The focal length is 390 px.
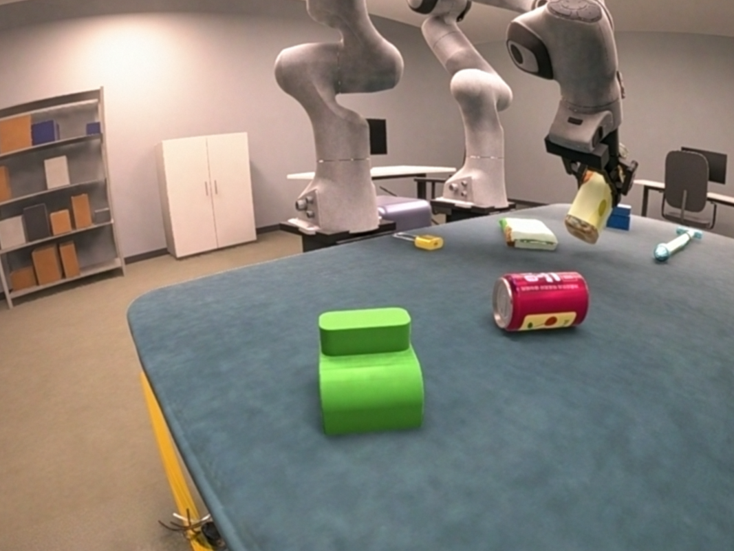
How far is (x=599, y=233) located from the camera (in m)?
0.58

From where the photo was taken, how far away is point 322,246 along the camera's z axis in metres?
0.78

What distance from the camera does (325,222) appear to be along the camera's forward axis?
752 millimetres

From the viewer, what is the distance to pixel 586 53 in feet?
1.19

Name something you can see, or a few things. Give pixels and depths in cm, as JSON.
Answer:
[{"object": "drink bottle", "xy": [592, 203], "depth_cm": 56.0}, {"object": "red drink can", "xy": [559, 304], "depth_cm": 33.0}, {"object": "green block", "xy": [361, 366], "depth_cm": 23.7}]

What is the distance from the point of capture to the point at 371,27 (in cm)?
65.0

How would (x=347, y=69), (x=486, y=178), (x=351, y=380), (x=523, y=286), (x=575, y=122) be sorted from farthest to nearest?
(x=486, y=178), (x=347, y=69), (x=575, y=122), (x=523, y=286), (x=351, y=380)

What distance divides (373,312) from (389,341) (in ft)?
0.09

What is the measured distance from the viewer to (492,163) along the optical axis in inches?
40.30

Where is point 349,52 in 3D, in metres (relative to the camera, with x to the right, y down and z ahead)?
(-0.028, -0.420, 0.655)

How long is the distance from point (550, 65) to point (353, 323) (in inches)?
17.18

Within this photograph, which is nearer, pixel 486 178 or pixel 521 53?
pixel 521 53

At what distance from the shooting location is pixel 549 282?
1.104ft

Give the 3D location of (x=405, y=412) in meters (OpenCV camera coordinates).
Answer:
(0.024, 0.083, 0.229)

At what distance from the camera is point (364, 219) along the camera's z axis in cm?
76.1

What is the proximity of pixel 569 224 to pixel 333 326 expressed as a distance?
50.0 cm

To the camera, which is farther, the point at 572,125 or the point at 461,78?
the point at 461,78

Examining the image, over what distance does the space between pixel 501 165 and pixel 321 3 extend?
0.67m
